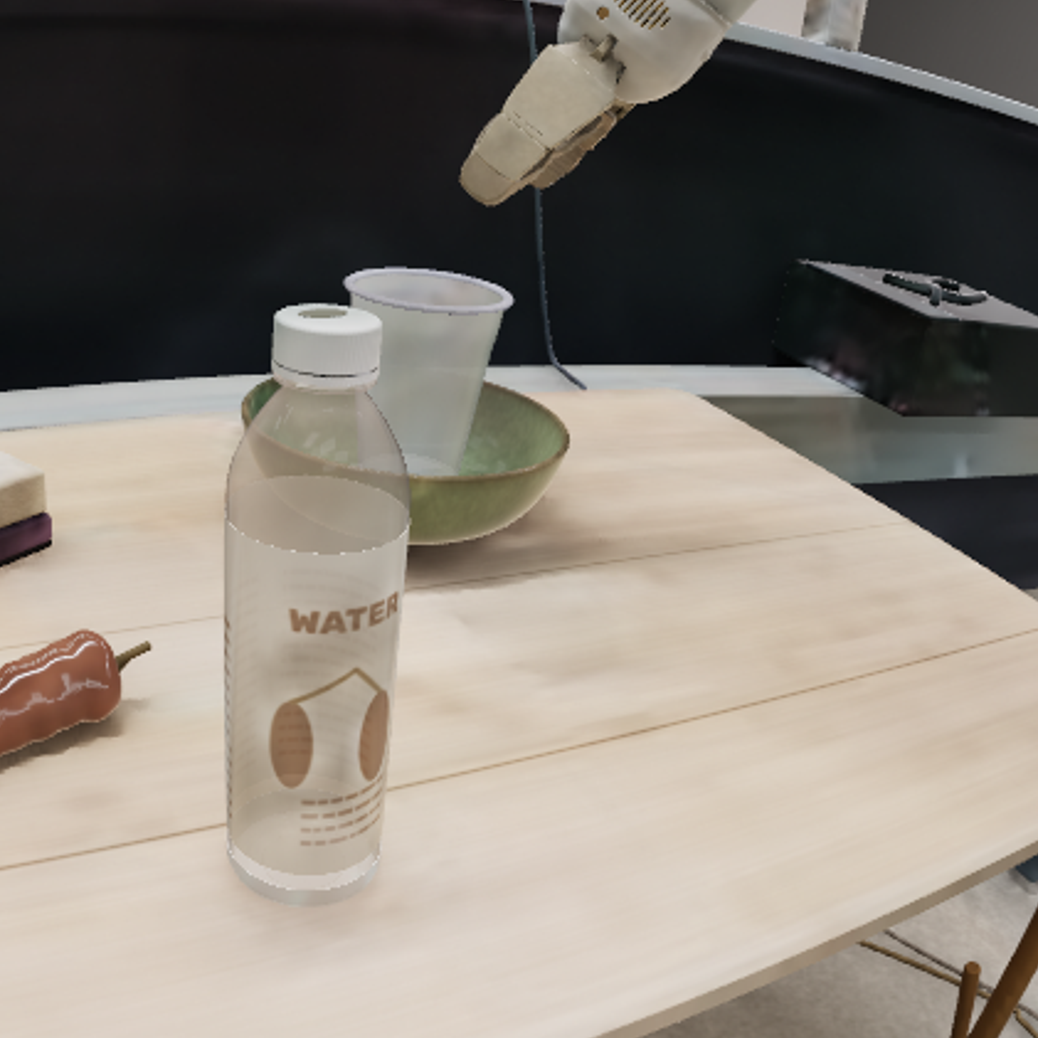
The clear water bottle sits 373 millimetres from the camera.
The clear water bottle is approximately 56 millimetres in width.
